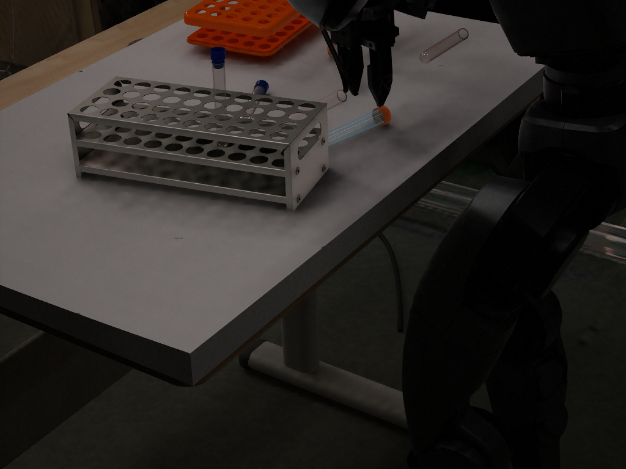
Is the distance from the camera to the silver metal tube rack at [168, 152] greater than the distance to the point at [66, 93]?
a) Yes b) No
Answer: b
Could you check which is nearer to the camera, the open clear tube at [428, 53] or the blue capped clear tube at [218, 80]?
a) the open clear tube b) the blue capped clear tube
Answer: b
Out of the point at [44, 344] and the point at [602, 141], which is closer in?
a) the point at [44, 344] b) the point at [602, 141]
Answer: b
Estimate depth: the orange capped blue tube at [357, 126].
a) 219 cm b) 138 cm c) 349 cm d) 86 cm
Answer: b
Is it the case that the point at [598, 381] lies farther from the camera than the point at [185, 284]?
a) Yes b) No
Answer: a
What depth would a depth sensor at the camera report for the point at [323, 271]?
a) 64 cm b) 19 cm c) 35 cm d) 119 cm
Answer: d
